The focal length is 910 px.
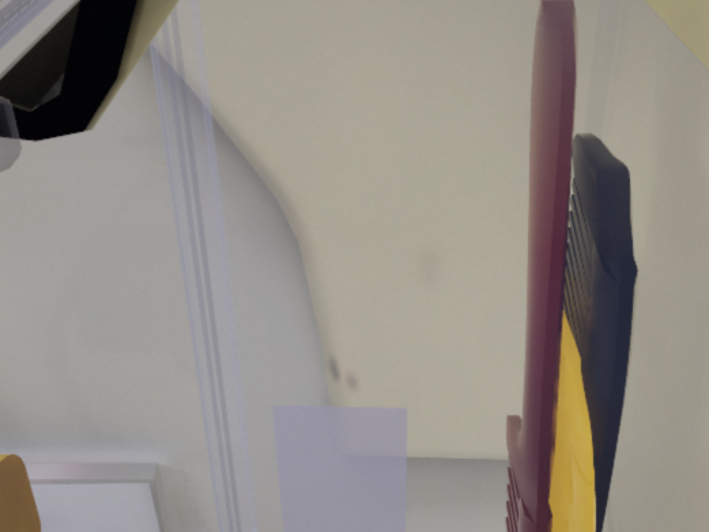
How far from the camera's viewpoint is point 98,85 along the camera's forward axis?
66 millimetres

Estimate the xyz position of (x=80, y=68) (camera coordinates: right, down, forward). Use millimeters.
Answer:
(-20, -14, 65)

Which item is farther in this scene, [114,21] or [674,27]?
[674,27]

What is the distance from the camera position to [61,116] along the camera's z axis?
6.7cm

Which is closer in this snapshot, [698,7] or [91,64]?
[91,64]

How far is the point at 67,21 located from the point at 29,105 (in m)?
0.019

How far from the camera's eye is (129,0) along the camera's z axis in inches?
2.46

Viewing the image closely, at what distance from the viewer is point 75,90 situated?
6.6 cm

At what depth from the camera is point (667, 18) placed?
14.5 cm

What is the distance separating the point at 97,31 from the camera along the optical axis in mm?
64

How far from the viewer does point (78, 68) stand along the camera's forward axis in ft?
0.213

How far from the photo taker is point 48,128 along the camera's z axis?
6.8 centimetres

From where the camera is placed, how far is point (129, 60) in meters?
0.066

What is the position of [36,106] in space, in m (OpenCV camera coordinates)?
(-0.024, -0.012, 0.069)

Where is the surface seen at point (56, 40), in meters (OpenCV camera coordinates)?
(-0.026, -0.020, 0.080)

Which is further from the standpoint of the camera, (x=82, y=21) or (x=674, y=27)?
(x=674, y=27)
